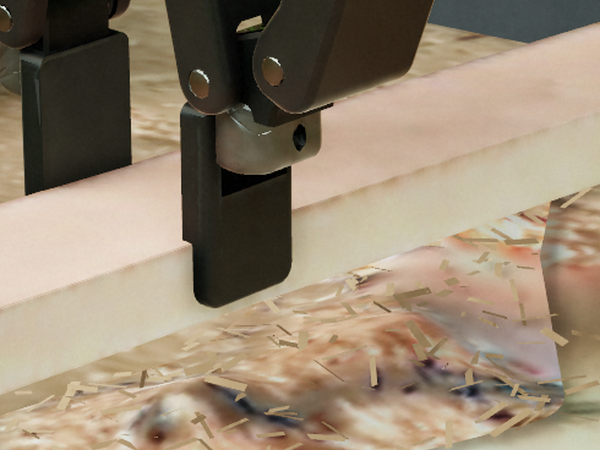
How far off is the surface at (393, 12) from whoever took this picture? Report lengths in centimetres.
59.2 centimetres
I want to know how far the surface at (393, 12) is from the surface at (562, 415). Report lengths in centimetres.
13.0 centimetres
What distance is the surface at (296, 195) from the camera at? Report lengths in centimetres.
65.0 centimetres
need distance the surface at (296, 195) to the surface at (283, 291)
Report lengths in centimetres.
1.8 centimetres
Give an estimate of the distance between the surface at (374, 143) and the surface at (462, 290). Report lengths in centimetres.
6.7 centimetres
